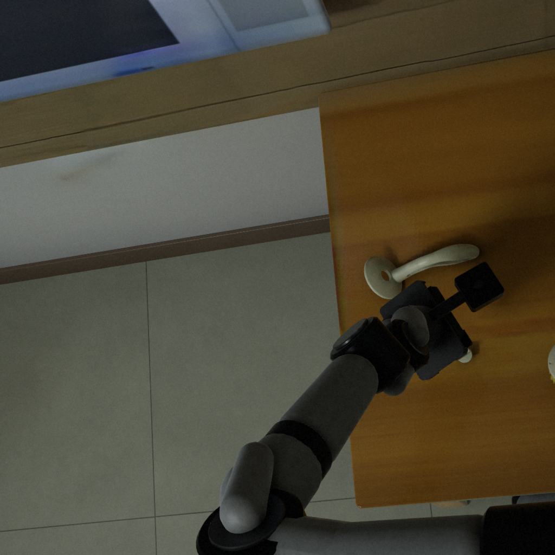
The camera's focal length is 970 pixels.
> From the camera, how far is the spot at (33, 5)?
1.04 meters.
> Which one is deeper in the image, the spot at (6, 172) or the white handled utensil at pixel (457, 257)?
The spot at (6, 172).
> If I'm looking through this camera, how far away is the spot at (518, 169)?
1.33 meters.
> the depth at the spot at (90, 498)?
2.17 meters.
> Distance of the spot at (472, 289) from the lens?
1.08 meters.
